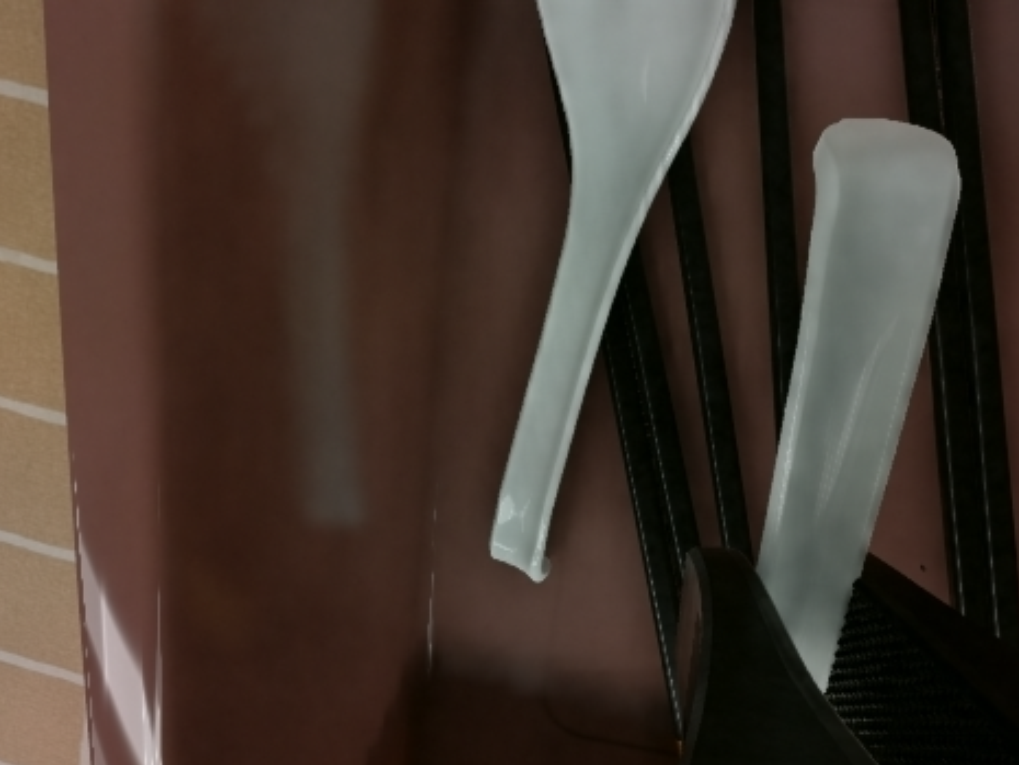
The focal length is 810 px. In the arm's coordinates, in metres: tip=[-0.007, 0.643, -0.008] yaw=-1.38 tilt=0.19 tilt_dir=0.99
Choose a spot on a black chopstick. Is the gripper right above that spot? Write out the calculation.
Black chopstick: pixel (774, 47)
Where the gripper would land: (723, 466)
Error right in the picture ≈ 0.003 m
Error up in the picture ≈ 0.083 m
Picture right, in the arm's axes = (cos(yaw), sin(yaw)) = (cos(-1.38), sin(-1.38)) = (0.190, -0.982)
Picture up, in the arm's axes = (-sin(yaw), cos(yaw)) = (0.982, 0.190)
Move = error right × picture right + error up × picture up = 0.003 × (0.190, -0.982) + 0.083 × (0.982, 0.190) = (0.082, 0.013) m
Target = tip + move = (-0.007, 0.643) + (0.082, 0.013) = (0.075, 0.656) m
Distance to move = √(0.082² + 0.013²) = 0.083 m
Lined up (within 0.02 m)? 0.083 ≥ 0.02, so no
